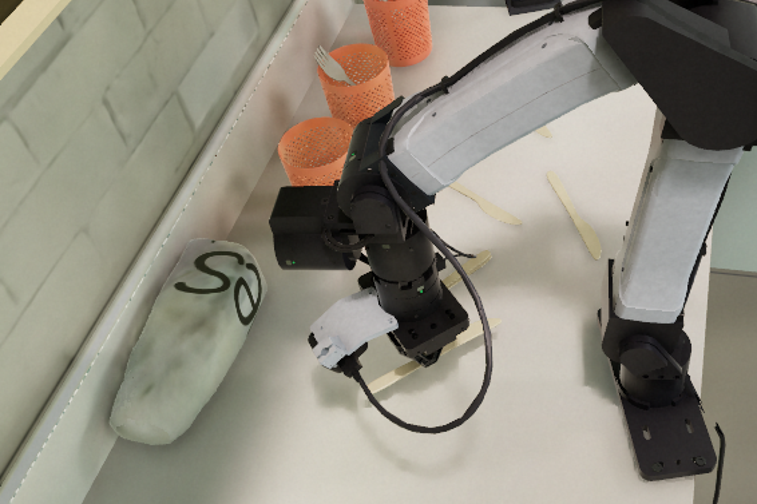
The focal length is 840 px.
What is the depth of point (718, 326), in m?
1.828
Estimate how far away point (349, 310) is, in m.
0.751
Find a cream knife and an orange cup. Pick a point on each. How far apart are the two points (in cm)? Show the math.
Cream knife: at (585, 231), depth ≈ 97.6 cm
Orange cup: at (412, 52), depth ≈ 121.5 cm
Gap across the image ≈ 34.8 cm
Depth gap = 121.5 - 97.6 = 23.9 cm
Straight-line distance = √(gap across the image² + depth gap²) = √(34.8² + 23.9²) = 42.2 cm
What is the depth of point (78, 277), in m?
0.832
